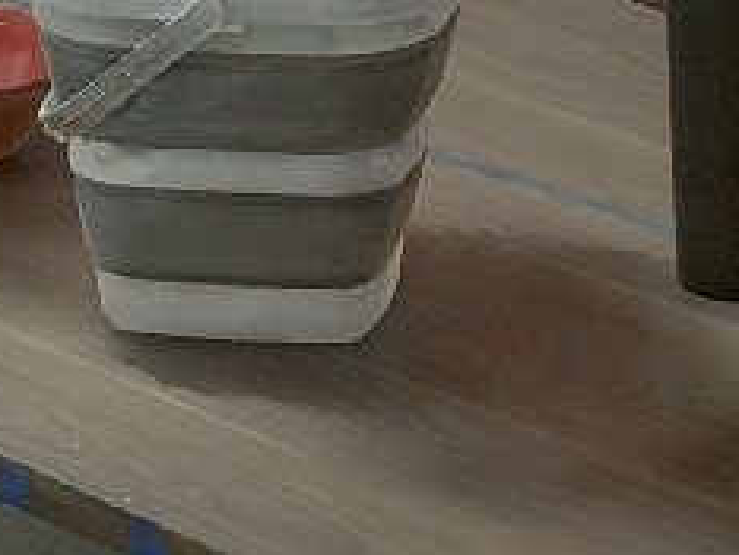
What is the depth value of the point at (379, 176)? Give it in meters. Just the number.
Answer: 3.7
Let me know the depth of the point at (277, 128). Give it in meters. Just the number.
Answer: 3.7
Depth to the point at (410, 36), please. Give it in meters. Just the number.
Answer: 3.7
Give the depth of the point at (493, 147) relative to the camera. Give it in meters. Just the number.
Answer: 4.1
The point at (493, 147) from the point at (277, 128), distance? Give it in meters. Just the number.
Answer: 0.4
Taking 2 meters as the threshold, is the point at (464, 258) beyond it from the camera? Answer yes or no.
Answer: yes
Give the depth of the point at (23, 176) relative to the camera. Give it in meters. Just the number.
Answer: 4.0
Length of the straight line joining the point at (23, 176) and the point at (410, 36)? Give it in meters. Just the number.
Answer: 0.4
